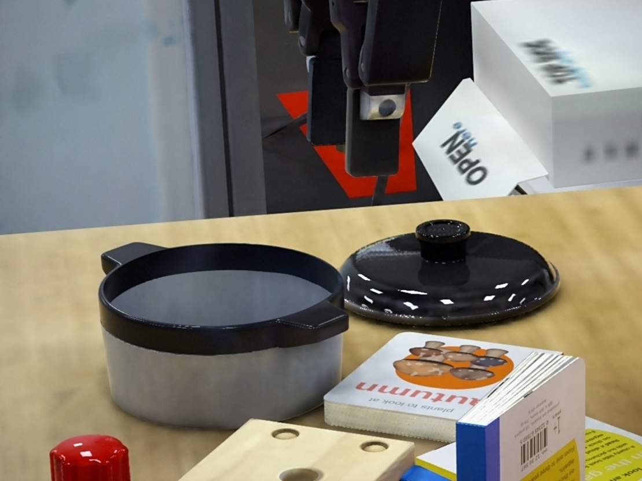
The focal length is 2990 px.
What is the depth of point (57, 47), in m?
2.27
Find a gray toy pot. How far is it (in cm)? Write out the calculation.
Location: (215, 352)
Edge pixels: (102, 334), (342, 337)
Apparent size = √((342 − 102)² + (337 − 334)²) = 240 px
Actual size ≈ 12.0 cm
Depth = focal length × actual size ÷ apparent size = 2990 × 12.0 ÷ 240 = 149.5 cm
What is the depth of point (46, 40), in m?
2.27
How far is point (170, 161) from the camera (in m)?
2.33
